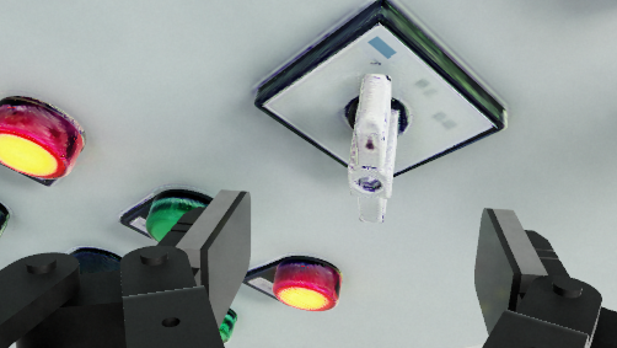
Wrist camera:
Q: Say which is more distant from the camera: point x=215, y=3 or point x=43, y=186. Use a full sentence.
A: Of the pair point x=215, y=3 and point x=43, y=186, the one farther out is point x=43, y=186.
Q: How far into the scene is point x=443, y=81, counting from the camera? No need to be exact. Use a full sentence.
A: The range from the camera to point x=443, y=81 is 16 cm.
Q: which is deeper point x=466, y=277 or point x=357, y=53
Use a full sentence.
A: Of the pair point x=466, y=277 and point x=357, y=53, the one farther out is point x=466, y=277.
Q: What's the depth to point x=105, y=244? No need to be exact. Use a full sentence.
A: The photo places point x=105, y=244 at a depth of 29 cm.
